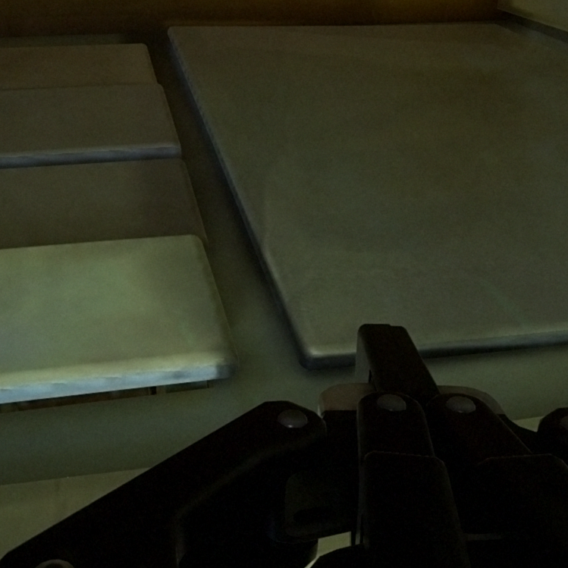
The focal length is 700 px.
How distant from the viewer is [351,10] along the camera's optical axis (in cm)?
104.3

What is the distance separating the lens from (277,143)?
1.902 ft

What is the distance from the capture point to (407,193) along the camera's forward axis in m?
0.503

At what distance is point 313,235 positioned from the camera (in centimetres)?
44.0

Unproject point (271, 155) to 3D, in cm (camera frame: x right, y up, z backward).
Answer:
(-1.0, 10.2, -55.5)

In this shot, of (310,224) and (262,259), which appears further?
(310,224)

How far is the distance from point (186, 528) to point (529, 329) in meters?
0.300

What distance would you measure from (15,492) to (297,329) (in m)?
0.155

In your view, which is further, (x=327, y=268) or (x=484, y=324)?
(x=327, y=268)

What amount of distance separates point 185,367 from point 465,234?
224 millimetres

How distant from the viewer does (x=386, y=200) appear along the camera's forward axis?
491 millimetres

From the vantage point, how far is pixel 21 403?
35.8 centimetres

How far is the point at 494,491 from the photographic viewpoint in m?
0.101

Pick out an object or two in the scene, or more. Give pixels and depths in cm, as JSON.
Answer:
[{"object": "drawer", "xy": [143, 287], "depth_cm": 35.7}]

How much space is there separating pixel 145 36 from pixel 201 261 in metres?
0.692

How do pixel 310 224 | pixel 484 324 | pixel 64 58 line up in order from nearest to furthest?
pixel 484 324 → pixel 310 224 → pixel 64 58

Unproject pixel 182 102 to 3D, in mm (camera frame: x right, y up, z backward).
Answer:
(-104, 185, -711)

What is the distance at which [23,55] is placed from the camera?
2.698 ft
